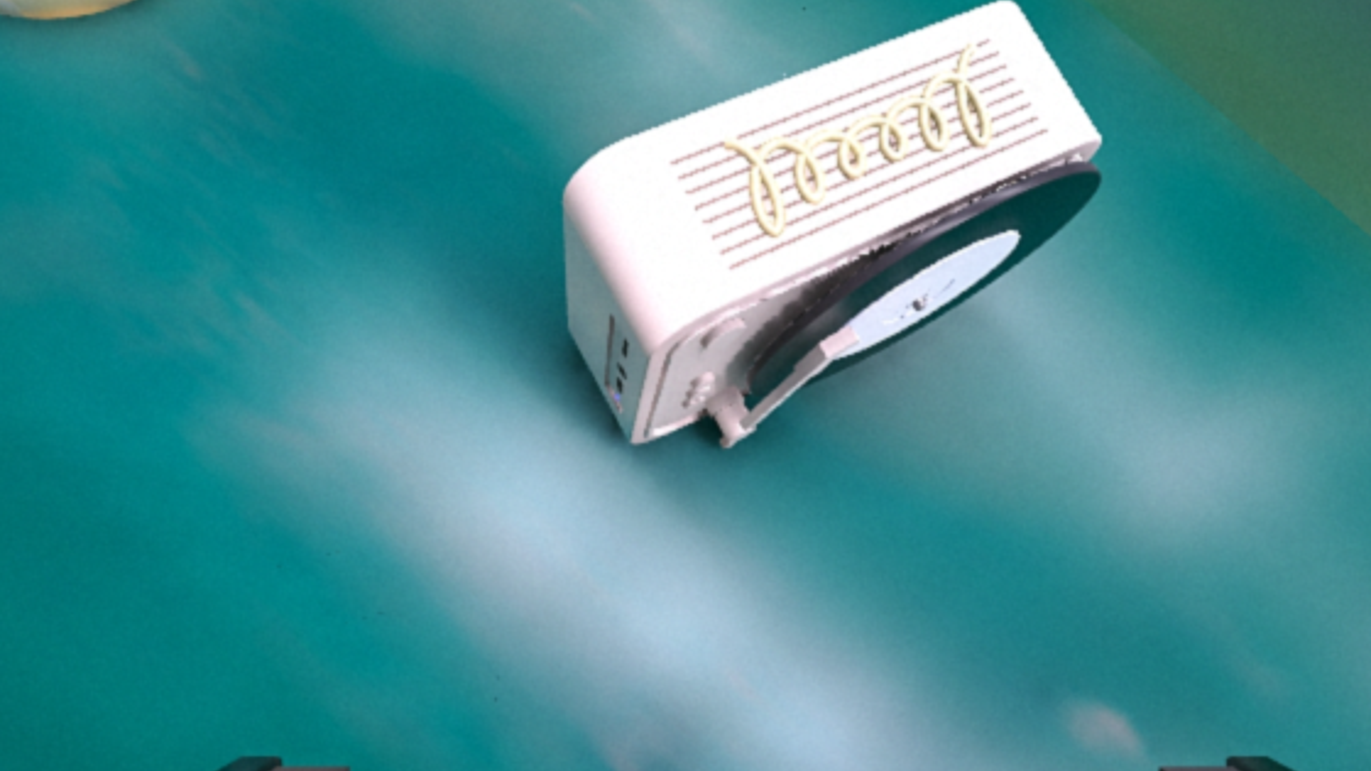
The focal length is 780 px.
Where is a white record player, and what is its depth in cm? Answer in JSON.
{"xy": [831, 250], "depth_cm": 16.3}
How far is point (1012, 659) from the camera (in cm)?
25.6
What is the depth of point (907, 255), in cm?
16.6
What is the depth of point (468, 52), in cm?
26.5
